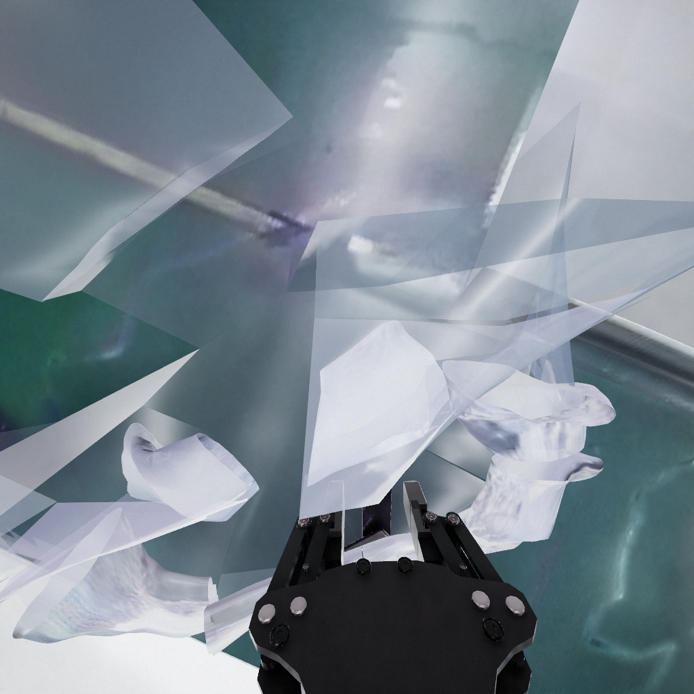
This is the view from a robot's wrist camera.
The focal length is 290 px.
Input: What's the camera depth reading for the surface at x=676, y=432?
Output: Roughly 18.7 centimetres from the viewpoint.
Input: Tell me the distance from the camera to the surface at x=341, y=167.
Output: It's 19.9 centimetres away.
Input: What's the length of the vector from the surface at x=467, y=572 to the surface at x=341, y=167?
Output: Around 23.2 centimetres.
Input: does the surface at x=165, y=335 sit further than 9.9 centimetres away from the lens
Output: yep
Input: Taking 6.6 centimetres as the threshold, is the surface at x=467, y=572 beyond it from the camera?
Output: yep
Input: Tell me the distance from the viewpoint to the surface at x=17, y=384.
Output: It's about 19.5 centimetres away.
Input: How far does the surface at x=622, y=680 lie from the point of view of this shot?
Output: It's about 18.0 centimetres away.
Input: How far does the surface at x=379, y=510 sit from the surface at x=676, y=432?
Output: The distance is about 19.7 centimetres.
